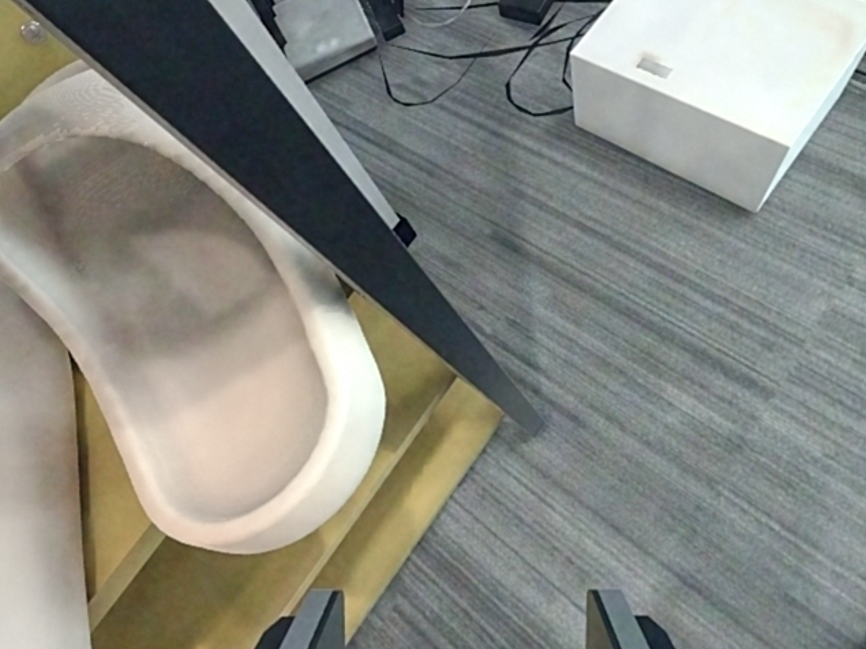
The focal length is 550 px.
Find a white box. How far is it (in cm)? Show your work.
Location: (675, 93)
Endpoints: (609, 5), (827, 113)
Size in pixels = √((827 − 609)² + (113 − 5)²) = 243 px
True size ≈ 28.6 cm
Distance = focal length × true size / size in pixels = 550 × 28.6 / 243 = 64.7 cm
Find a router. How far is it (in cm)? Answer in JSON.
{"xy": [308, 30], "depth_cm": 95.4}
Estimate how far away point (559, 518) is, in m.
0.626
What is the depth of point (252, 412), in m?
0.201
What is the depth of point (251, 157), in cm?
13.4
